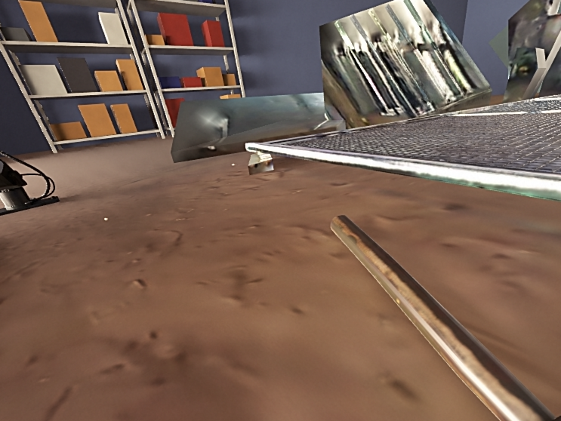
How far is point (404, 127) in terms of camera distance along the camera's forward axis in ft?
4.73

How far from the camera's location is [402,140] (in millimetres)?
1026

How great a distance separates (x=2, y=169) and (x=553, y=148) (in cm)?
163.2

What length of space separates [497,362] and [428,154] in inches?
25.94

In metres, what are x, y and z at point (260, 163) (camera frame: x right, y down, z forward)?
(-0.057, -0.194, 1.145)

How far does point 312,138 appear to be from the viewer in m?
1.39

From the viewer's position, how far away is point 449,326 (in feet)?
0.82

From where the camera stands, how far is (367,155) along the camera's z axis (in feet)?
2.10

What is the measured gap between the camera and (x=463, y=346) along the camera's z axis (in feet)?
0.74

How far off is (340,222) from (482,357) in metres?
0.34

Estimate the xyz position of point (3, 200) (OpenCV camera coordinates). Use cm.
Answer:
(-87.9, -2.4, 101.9)

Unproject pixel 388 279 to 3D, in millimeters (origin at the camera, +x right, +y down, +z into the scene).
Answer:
(160, 99, 344)

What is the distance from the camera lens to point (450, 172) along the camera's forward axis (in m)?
0.46

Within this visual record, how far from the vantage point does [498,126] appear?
3.550 feet

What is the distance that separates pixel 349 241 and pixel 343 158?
32.5 centimetres

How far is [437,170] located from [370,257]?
0.809 feet

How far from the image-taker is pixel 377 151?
0.85 meters
